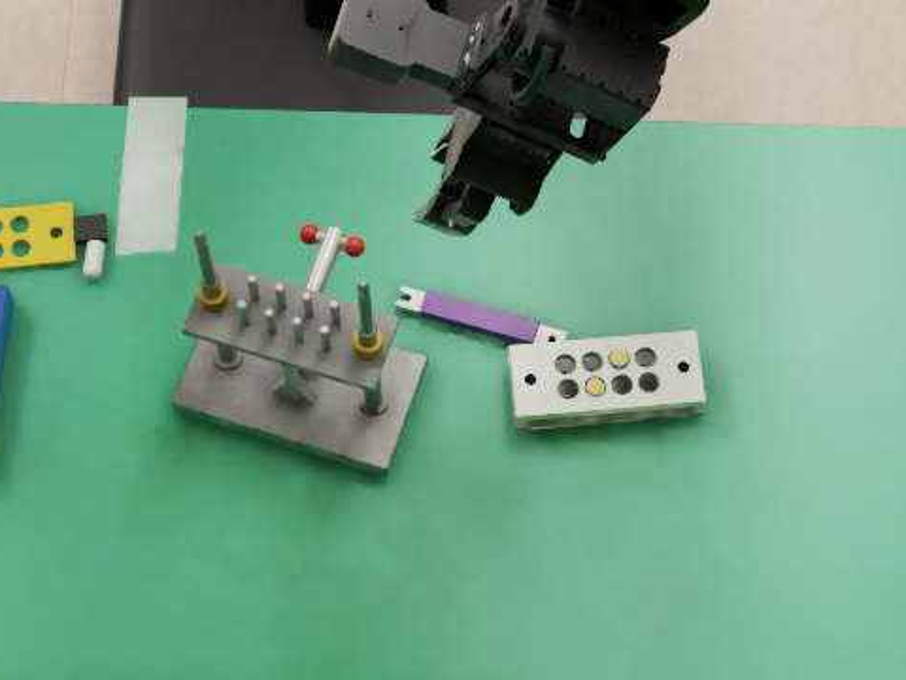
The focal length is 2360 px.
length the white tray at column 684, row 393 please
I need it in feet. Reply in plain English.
It measures roughly 0.5 feet.

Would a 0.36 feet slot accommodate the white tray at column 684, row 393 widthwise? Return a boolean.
true

